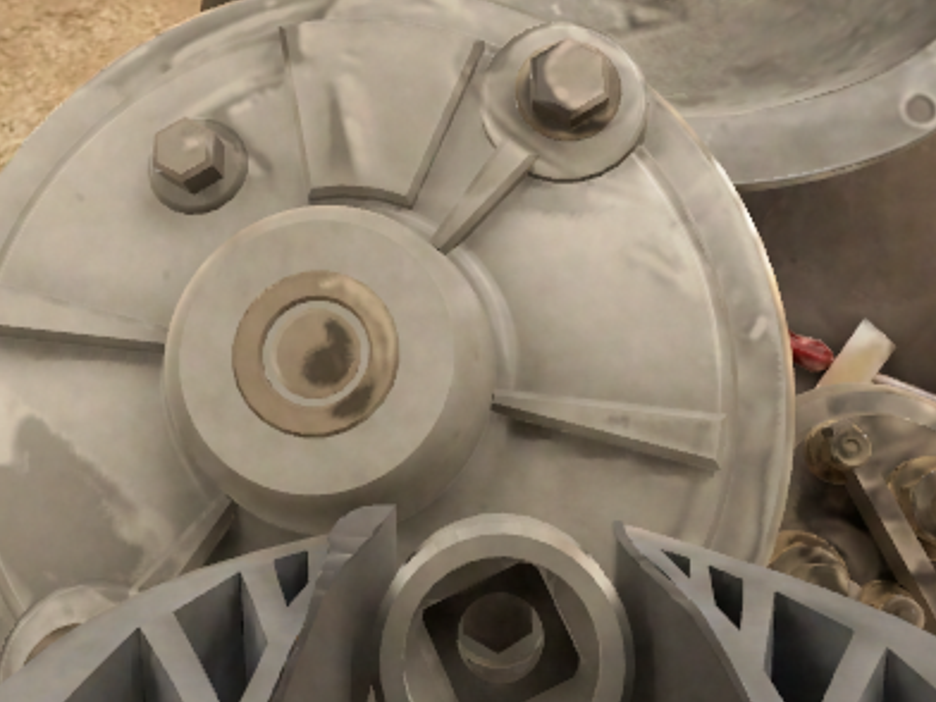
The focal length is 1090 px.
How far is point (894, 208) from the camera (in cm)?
56.2
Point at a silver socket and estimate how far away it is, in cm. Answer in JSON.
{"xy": [571, 681], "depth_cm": 10.9}
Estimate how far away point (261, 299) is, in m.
0.142
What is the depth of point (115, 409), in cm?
16.0
